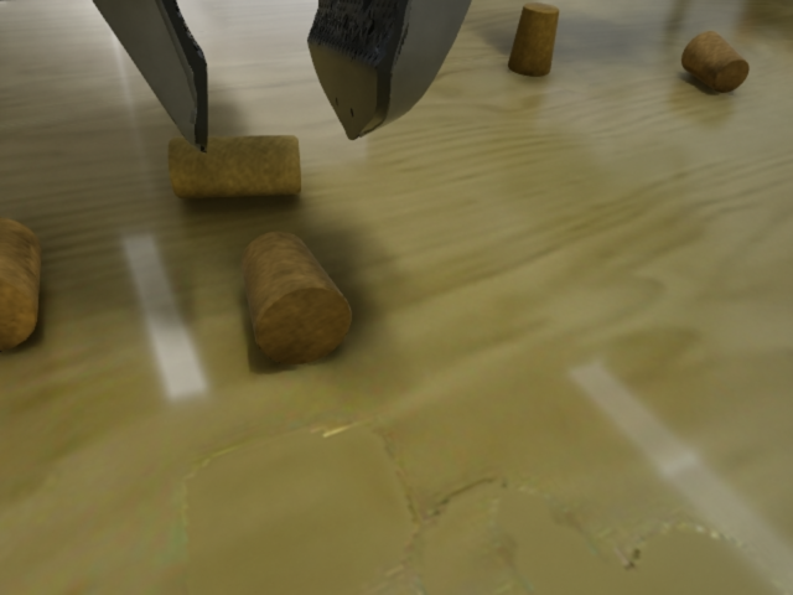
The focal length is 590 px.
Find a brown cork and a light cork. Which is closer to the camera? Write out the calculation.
Brown cork: pixel (311, 316), depth ≈ 13.3 cm
Light cork: pixel (258, 154), depth ≈ 18.4 cm
Comparison: 13.3 < 18.4
Answer: brown cork
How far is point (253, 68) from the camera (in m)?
0.288
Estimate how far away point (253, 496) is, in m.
0.114
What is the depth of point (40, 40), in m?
0.298
